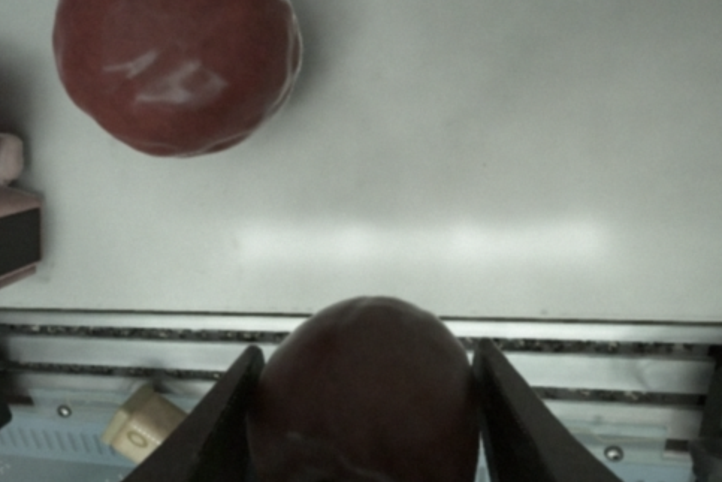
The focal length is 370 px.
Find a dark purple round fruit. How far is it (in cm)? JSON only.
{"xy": [341, 385], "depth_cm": 7.0}
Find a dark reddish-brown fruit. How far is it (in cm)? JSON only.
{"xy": [130, 56], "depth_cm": 10.5}
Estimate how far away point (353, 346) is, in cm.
7.6
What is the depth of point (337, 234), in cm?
19.0
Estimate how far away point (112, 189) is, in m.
0.20
